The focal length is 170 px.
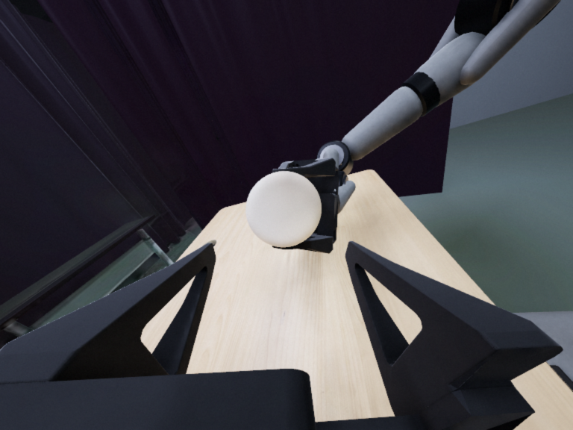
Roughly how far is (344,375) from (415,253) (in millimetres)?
198

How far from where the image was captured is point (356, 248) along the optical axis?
10.6cm

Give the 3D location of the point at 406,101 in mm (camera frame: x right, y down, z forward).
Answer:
(185, -176, 270)

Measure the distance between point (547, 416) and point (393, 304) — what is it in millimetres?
114

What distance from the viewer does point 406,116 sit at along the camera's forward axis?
0.910 ft

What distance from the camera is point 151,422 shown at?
31 mm

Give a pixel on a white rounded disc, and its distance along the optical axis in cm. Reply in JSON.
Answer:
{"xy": [298, 208], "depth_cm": 14.2}

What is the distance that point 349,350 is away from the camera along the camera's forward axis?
7.80 inches

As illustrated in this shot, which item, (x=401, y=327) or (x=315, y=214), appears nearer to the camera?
(x=315, y=214)

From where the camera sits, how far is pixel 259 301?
0.960 feet

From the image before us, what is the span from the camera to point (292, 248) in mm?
163

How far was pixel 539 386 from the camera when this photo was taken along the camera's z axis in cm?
13.9

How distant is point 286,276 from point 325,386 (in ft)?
0.517

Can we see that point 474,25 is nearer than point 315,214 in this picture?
No

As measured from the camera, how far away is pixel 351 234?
351 mm

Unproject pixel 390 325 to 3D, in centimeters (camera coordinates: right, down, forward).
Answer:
(5.4, 5.7, 9.0)

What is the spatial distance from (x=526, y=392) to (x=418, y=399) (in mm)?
178
